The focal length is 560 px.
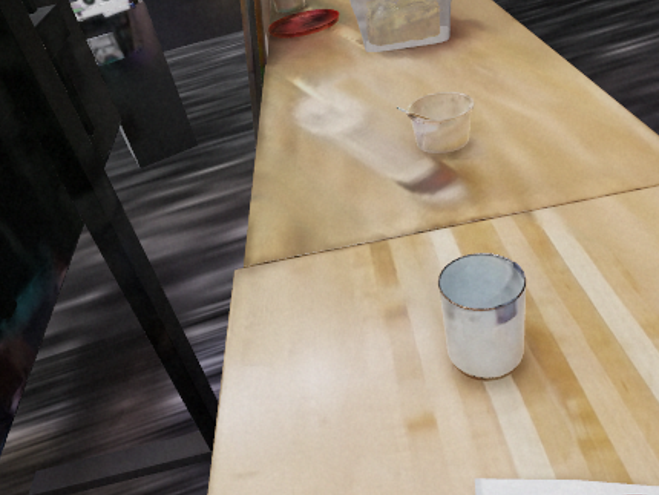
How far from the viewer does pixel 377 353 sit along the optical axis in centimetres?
56.5

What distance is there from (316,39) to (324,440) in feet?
3.895

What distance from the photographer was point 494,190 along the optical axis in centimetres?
75.1

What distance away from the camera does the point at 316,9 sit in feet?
5.358

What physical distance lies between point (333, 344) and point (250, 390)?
9.6cm

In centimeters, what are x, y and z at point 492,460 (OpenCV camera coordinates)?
(13.1, 17.1, 45.1)

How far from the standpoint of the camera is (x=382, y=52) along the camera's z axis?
1269mm

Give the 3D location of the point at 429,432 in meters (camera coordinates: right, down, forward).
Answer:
(0.086, 0.159, 0.483)

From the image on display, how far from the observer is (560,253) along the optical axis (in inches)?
24.70

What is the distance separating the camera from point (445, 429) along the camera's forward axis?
0.482 m

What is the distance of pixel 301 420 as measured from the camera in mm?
520

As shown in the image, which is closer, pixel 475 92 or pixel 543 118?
pixel 543 118

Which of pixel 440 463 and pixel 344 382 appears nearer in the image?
pixel 440 463

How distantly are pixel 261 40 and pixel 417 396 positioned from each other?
41.37 inches

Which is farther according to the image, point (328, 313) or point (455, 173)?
point (455, 173)

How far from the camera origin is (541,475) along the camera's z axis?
1.422 ft

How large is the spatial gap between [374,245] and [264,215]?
0.192 meters

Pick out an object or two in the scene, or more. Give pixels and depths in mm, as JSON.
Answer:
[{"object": "red lid", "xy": [311, 26], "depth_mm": 1536}, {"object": "whitish container", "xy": [451, 111], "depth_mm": 893}]
